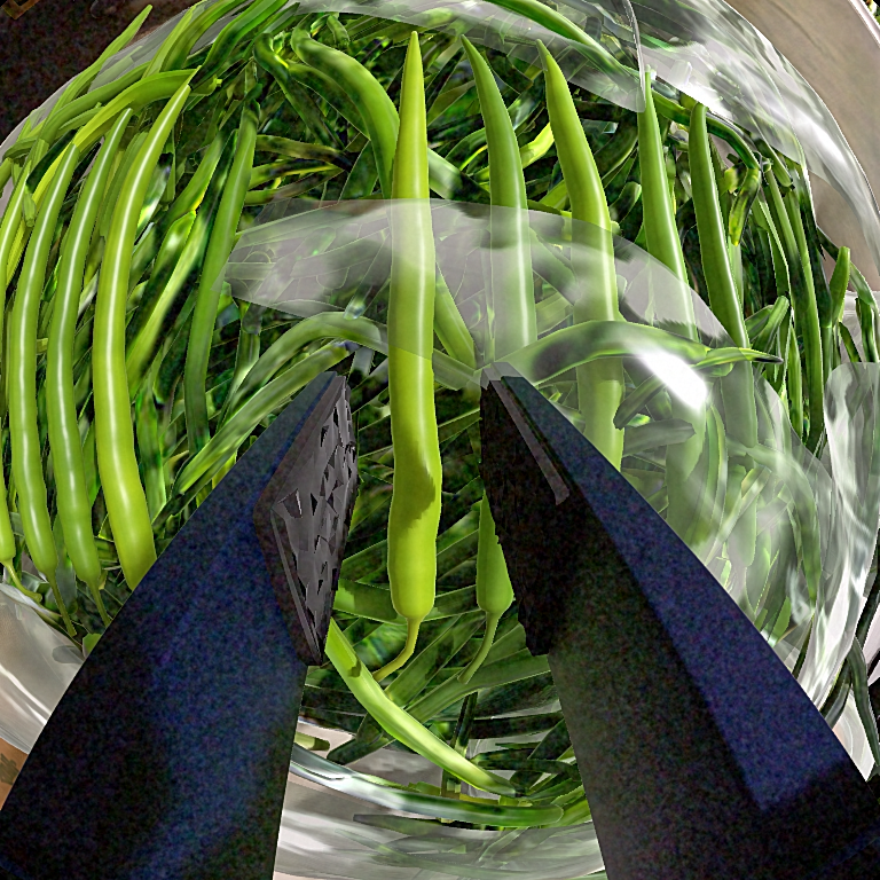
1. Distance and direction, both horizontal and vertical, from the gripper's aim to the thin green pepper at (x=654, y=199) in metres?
right by 0.077, then up by 0.061
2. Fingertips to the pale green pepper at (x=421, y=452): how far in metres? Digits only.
0.020
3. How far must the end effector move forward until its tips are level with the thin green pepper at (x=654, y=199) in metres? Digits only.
0.045
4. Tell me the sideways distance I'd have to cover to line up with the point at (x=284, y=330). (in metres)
left by 0.057
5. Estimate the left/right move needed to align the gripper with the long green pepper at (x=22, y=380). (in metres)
left by 0.153
